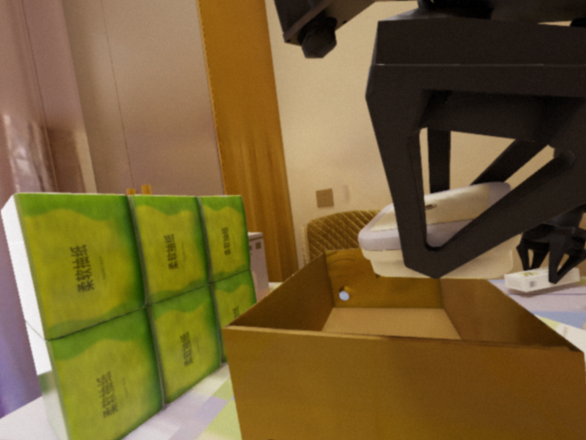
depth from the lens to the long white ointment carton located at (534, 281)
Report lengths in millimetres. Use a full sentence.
The distance from the camera to the long white ointment carton located at (534, 281) is 407 mm.

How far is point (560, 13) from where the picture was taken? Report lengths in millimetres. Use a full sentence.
The distance from the camera to point (560, 13) comes out to 94 mm.

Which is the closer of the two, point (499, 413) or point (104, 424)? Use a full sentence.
Of point (499, 413) and point (104, 424), the one in front from the camera's view is point (499, 413).

